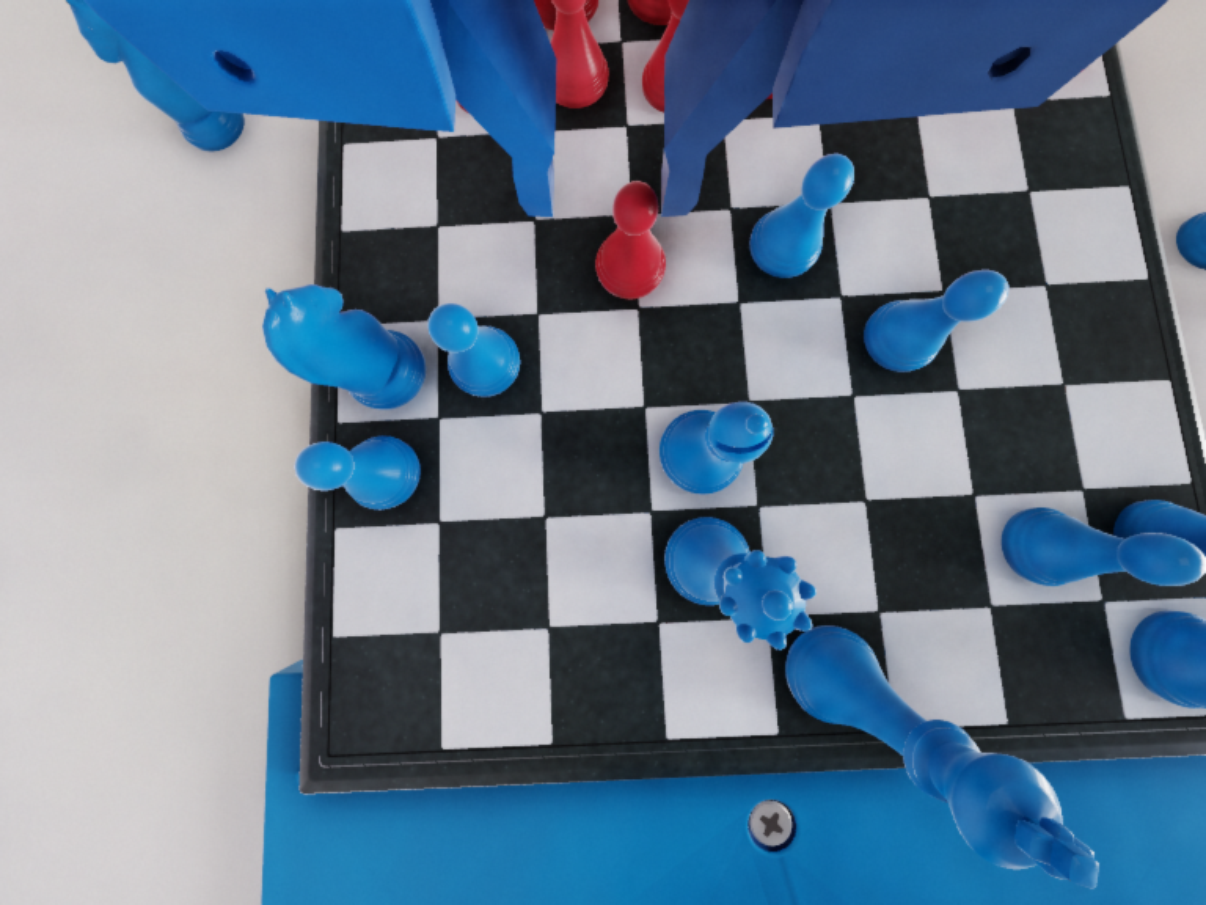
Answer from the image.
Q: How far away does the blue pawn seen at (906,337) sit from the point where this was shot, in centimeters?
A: 7.9 cm
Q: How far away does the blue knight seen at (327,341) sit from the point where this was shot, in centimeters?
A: 6.6 cm
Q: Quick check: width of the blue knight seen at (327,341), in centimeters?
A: 1.5 cm
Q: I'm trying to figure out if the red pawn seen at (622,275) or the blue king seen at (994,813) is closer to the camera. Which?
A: the blue king
